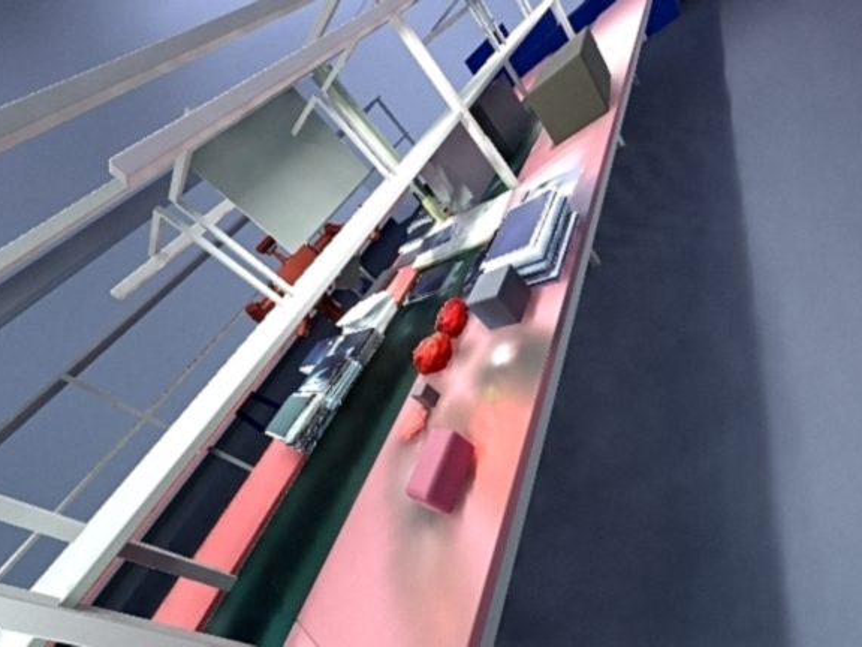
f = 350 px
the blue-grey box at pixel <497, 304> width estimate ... 18 centimetres
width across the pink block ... 11 centimetres
